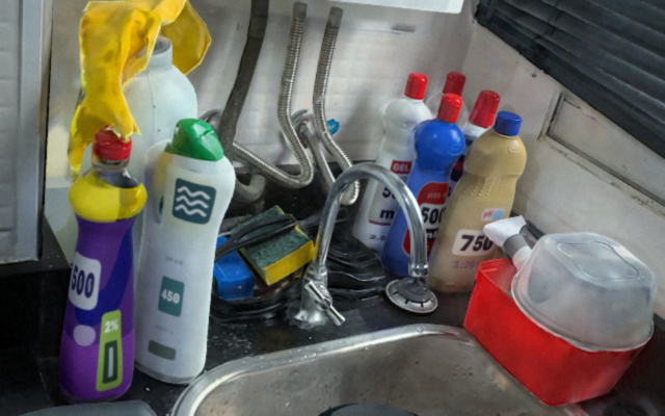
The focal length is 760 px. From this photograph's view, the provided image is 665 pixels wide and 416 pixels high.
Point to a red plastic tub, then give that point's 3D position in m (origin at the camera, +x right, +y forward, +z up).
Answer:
[580, 373], at (0.261, 0.797, -0.175)

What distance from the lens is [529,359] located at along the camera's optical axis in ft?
2.738

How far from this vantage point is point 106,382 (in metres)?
0.684

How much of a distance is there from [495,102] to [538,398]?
1.235ft

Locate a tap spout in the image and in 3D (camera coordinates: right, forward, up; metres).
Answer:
(411, 210), at (0.077, 0.729, -0.003)

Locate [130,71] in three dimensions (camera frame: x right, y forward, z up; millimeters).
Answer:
(-172, 642, 116)

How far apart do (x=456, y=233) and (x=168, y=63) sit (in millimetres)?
440

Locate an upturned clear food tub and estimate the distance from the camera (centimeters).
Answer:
[565,303], 78.8 centimeters

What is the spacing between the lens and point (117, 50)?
0.611m

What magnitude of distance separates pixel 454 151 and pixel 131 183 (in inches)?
18.06

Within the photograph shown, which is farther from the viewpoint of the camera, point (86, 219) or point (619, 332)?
point (619, 332)

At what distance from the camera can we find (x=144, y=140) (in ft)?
2.267

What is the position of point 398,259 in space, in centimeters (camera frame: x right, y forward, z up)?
(8.8, 101.0, -6.9)

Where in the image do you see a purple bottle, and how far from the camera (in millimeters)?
[84, 369], 671 millimeters

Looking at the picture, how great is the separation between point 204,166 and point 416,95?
42.0 centimetres

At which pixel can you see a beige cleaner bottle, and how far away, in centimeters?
(461,250), 97.8 centimeters

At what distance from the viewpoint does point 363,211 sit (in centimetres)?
105.7

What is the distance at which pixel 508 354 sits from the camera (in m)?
0.861

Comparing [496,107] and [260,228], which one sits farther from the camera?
[496,107]

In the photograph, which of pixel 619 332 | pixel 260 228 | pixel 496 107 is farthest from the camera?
pixel 496 107

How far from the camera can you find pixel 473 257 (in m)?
0.990

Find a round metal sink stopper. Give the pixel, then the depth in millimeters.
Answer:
(396, 290), 955 millimeters

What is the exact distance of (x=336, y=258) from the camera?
3.273 ft
